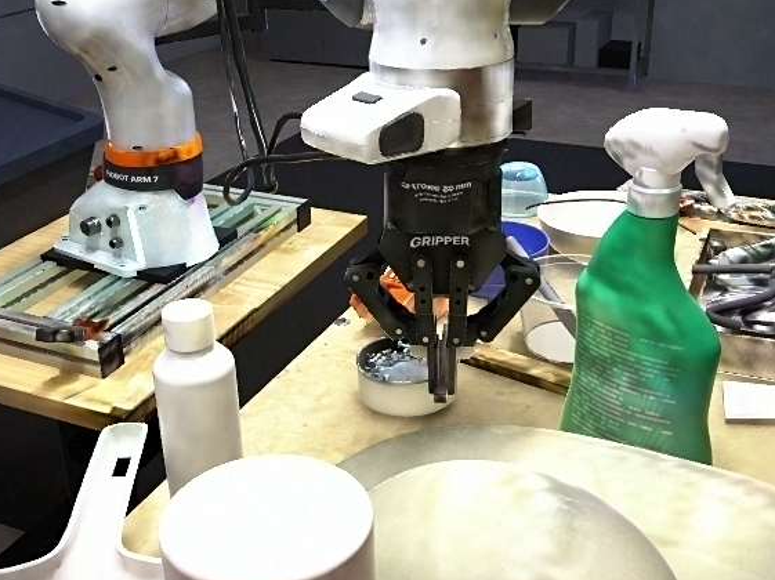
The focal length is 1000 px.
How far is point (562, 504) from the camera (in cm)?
45.6
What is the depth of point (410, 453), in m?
0.67
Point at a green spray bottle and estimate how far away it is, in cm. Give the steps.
Position in the image: (656, 365)
Endpoints: (576, 325), (719, 341)
Span in the image = sqrt((719 - 576)^2 + (341 - 325)^2) = 144 px
Physical span ≈ 10.1 cm
Depth = focal length * physical span / span in the image = 1000 * 10.1 / 144 = 70.1 cm
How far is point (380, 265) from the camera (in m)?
0.66
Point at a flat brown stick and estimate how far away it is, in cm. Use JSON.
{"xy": [521, 372], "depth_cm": 85.4}
